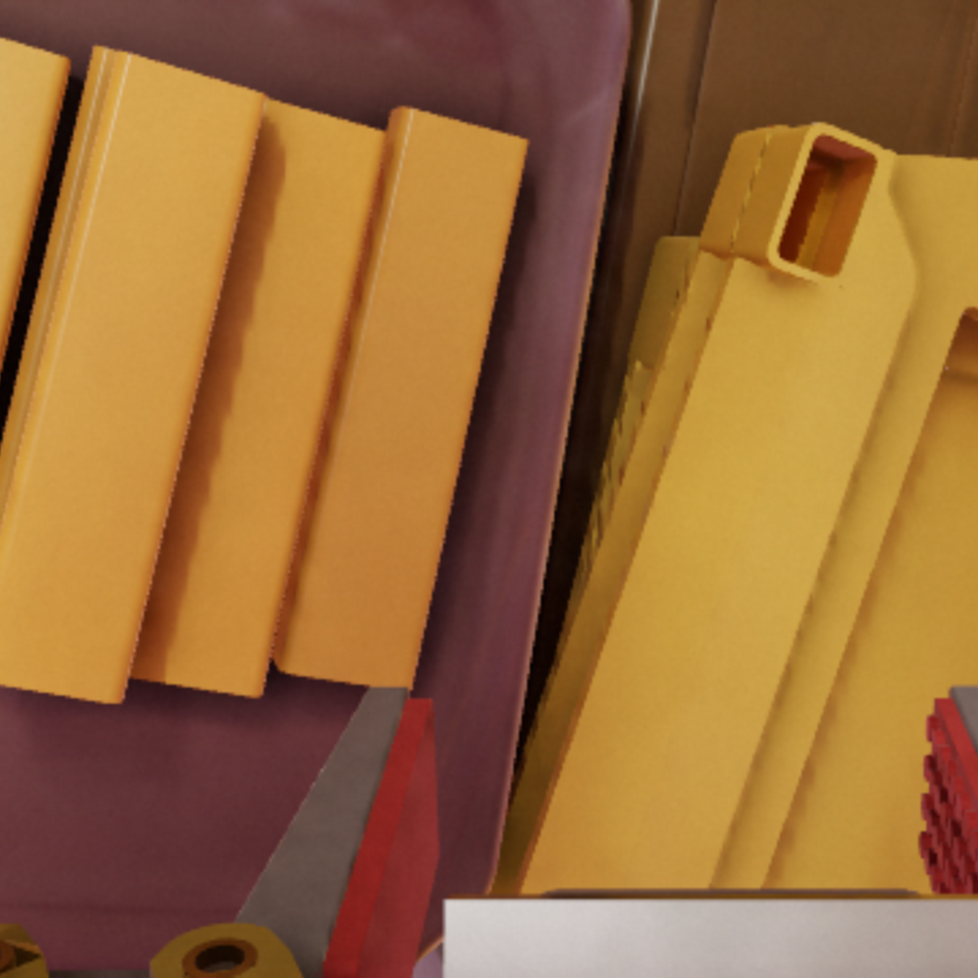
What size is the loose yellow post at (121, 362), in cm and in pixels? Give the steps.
Physical size ≈ 13.7 cm
Edges: (42, 692), (192, 70)
Apparent size = √((192 − 42)² + (692 − 70)²) = 640 px
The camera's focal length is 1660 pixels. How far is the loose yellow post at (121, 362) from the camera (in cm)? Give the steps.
Distance = focal length × physical size ÷ apparent size = 1660 × 13.7 ÷ 640 = 35.5 cm
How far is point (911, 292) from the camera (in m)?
0.42
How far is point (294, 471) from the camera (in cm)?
38.9
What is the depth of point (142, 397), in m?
0.36
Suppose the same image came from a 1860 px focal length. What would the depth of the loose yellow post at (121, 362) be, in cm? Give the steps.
Distance = focal length × physical size ÷ apparent size = 1860 × 13.7 ÷ 640 = 39.8 cm
